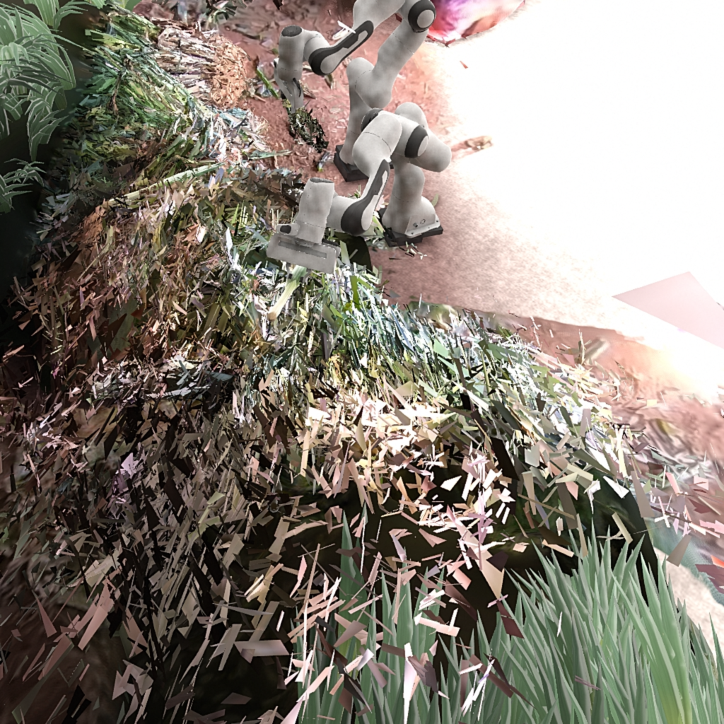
Compared with the surface at (662, 614), is the leek @ (288, 290) closer to the camera? (yes/no)
no

Which one is more in the foreground, the surface at (558, 567) or the surface at (467, 438)?
surface at (558, 567)

From where this photo was taken, how far away is the surface at (666, 312)? In metres, please. Just the number.
2.8

How far does the camera sit from the surface at (1, 504)? In metres, please. Just the number.
2.3

In this picture, how far from the camera is the surface at (197, 228)? In metres, please. Just the number.
2.6

Please verify whether the lens is less than 4 m from the surface at (640, 587). (yes/no)
yes

How far are the surface at (467, 438) and the leek @ (288, 290) from each other? In metres, please. Just the number.
0.7

